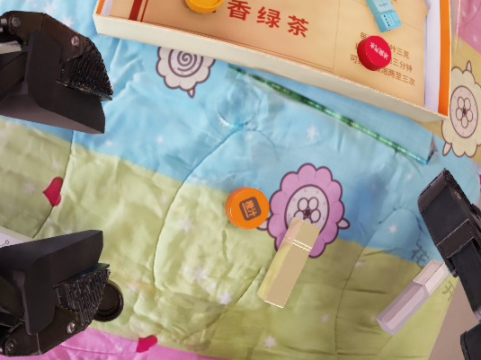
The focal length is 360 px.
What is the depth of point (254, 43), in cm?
26.6
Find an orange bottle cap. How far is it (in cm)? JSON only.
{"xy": [244, 200], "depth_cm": 25.6}
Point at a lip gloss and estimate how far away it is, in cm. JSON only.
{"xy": [403, 301], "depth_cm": 30.2}
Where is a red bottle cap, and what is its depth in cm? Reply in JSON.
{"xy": [378, 54], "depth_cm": 28.5}
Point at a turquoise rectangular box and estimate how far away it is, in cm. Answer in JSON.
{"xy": [386, 16], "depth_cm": 28.9}
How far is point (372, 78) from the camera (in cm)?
29.8
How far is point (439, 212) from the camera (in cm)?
19.7
